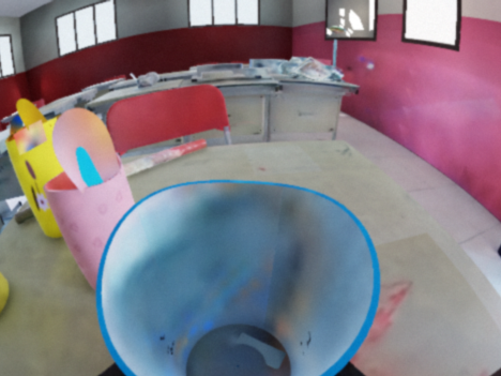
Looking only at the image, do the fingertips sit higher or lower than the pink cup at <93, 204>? lower
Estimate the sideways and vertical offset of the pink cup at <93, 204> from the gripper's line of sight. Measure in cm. 9.0 left; 3.7 up
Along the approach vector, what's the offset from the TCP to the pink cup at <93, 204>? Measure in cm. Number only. 5.0
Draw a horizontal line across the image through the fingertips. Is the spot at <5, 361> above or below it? below
